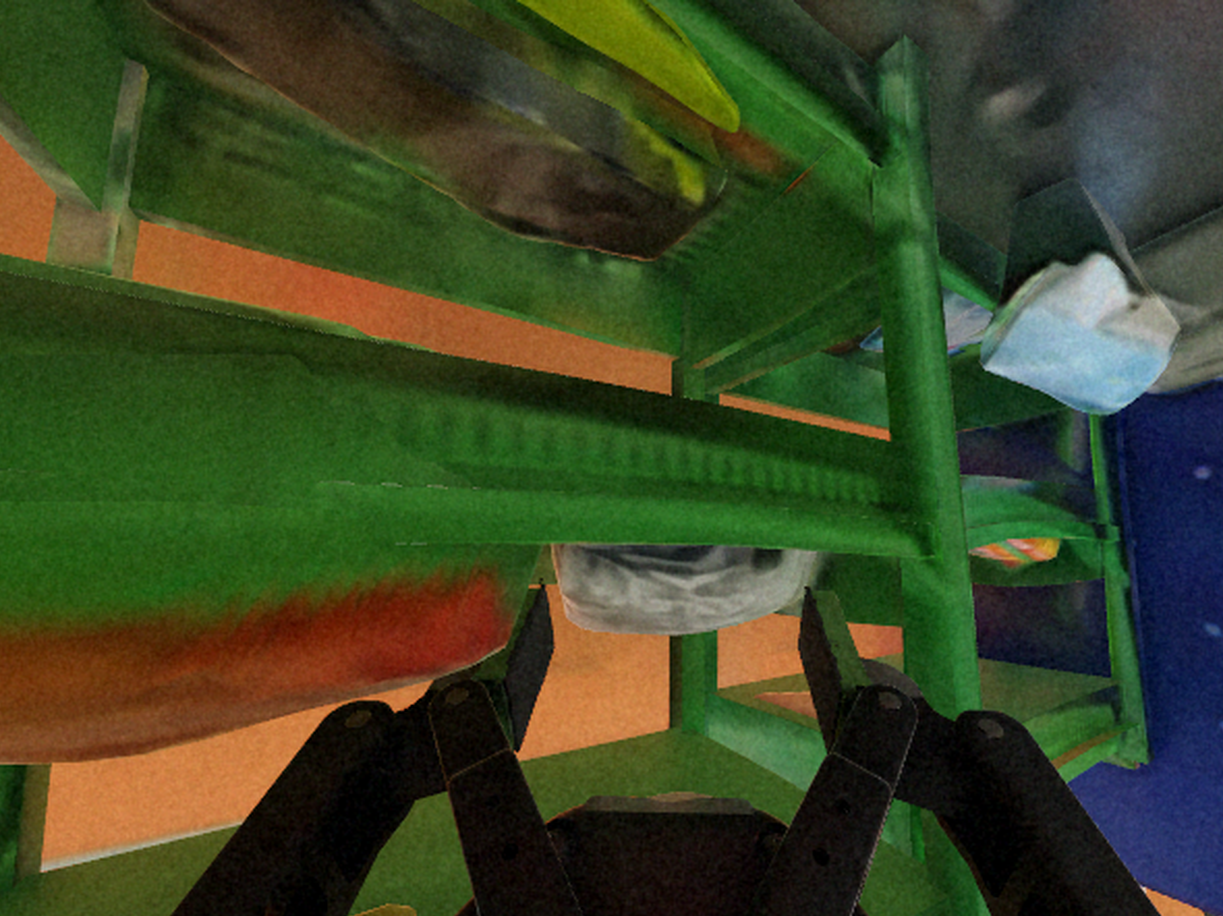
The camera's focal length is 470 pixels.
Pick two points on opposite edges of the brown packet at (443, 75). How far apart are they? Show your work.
Actual size ≈ 7.0 cm
Edges: (398, 166), (478, 6)
Apparent size = √((478 - 398)² + (166 - 6)²) = 179 px
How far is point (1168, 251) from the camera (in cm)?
29.5
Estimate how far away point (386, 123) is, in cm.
18.5
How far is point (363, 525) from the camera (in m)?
0.084
